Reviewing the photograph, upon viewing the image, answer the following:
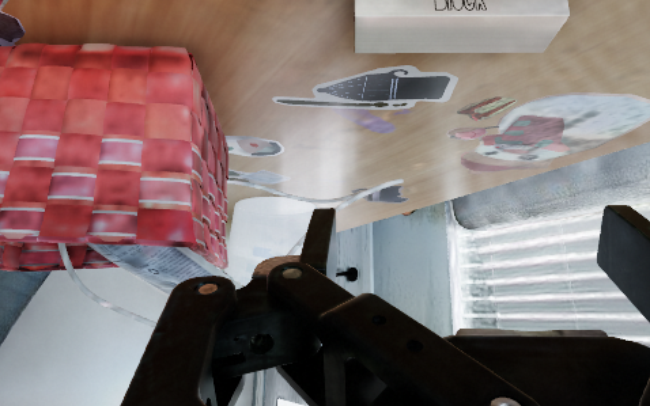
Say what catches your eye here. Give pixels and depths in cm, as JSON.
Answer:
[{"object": "white cable", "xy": [337, 200], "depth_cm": 41.9}, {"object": "block", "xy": [393, 26], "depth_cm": 16.5}, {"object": "red basket", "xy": [72, 129], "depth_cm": 19.6}]

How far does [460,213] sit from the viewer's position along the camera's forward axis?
1.538m

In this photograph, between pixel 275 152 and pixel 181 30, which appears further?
pixel 275 152

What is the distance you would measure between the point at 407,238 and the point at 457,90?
1732 mm

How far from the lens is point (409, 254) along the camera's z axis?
75.50 inches

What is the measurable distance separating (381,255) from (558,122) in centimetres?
180.8

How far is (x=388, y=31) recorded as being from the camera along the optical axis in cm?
16.8

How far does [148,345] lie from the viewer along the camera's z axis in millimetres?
93

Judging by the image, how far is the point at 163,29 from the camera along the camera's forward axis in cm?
19.7

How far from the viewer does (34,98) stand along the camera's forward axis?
19.9 centimetres

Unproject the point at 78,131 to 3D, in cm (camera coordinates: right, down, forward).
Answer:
(-10.0, -3.0, 19.6)

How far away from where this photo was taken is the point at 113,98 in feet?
0.654

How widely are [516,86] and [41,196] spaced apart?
0.729ft

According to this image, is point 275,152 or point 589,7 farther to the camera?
point 275,152

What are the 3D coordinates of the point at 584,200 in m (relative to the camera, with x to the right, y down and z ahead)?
(0.682, -0.010, 1.217)

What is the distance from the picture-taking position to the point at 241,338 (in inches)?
4.33

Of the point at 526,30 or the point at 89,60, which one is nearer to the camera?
the point at 526,30

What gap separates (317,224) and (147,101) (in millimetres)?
106
